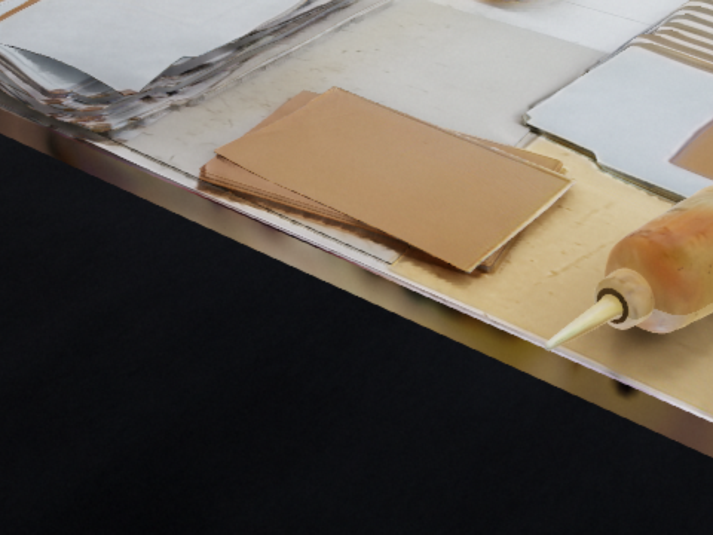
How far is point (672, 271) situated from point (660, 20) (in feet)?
1.46

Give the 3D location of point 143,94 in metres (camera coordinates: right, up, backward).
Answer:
(-0.160, 0.130, -0.818)

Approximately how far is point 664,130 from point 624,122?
0.03 metres

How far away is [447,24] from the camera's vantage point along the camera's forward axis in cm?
95.8

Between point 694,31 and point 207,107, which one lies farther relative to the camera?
point 694,31

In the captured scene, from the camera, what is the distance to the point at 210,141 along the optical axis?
0.78 m

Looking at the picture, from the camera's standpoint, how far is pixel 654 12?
1.00 meters

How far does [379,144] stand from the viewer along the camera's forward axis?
0.77m

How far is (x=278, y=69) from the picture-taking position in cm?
87.4

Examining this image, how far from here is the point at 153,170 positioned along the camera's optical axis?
29.40 inches

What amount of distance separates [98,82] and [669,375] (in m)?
0.46

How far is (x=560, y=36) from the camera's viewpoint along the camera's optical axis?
0.95 m

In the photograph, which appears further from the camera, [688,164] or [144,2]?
[144,2]

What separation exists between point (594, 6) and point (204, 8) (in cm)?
36.3

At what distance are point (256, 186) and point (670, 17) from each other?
0.45m

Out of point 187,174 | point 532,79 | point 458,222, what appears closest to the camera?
point 458,222

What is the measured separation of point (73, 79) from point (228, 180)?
16.4 centimetres

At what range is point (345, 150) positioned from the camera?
763mm

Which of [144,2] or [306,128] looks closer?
[306,128]

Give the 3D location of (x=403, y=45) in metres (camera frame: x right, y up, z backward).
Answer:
(0.039, 0.186, -0.920)

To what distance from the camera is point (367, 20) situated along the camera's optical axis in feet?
3.14

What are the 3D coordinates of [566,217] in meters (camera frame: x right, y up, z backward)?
(0.137, 0.033, -0.722)

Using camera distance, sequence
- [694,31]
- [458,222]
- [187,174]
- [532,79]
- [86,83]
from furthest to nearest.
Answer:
1. [694,31]
2. [532,79]
3. [86,83]
4. [187,174]
5. [458,222]
